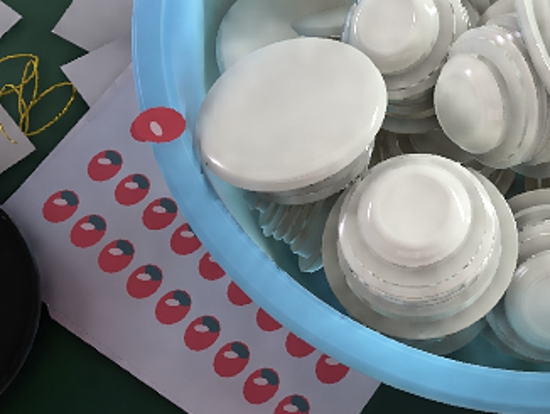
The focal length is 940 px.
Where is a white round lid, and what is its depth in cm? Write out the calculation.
Pixel: (285, 120)
Edge pixels: (261, 199), (318, 37)
Apparent size = sqrt((318 - 261)^2 + (199 - 37)^2) = 172 px
True size: about 7.8 cm
Depth = focal length * true size / apparent size = 940 * 7.8 / 172 = 42.6 cm
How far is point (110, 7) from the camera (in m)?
0.573
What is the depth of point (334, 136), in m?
0.390
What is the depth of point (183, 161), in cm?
39.7
